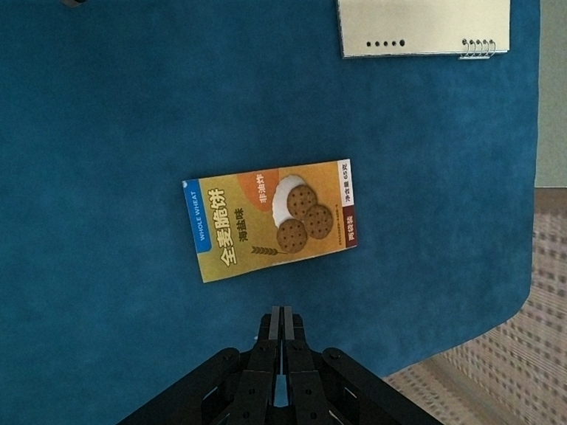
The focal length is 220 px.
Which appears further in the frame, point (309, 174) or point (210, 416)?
point (309, 174)

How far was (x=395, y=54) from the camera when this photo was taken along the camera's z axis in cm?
22.8

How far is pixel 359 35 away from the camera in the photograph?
0.214 m

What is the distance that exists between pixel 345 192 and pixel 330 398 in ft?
0.517

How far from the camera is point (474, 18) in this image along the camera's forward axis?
0.244 metres

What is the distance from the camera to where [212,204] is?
18.5 cm

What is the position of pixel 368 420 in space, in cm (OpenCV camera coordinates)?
(3.5, 8.5, 9.1)

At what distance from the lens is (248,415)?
80 mm

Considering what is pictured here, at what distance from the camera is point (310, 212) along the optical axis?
208 mm

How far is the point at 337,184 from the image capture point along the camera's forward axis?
21.2 centimetres

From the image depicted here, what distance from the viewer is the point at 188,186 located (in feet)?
0.588

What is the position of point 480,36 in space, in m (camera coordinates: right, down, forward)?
(0.220, -0.197, 0.249)

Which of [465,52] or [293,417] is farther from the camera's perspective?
[465,52]

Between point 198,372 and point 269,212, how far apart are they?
0.406 ft

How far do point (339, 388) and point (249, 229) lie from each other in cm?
12.6

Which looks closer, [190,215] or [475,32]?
[190,215]
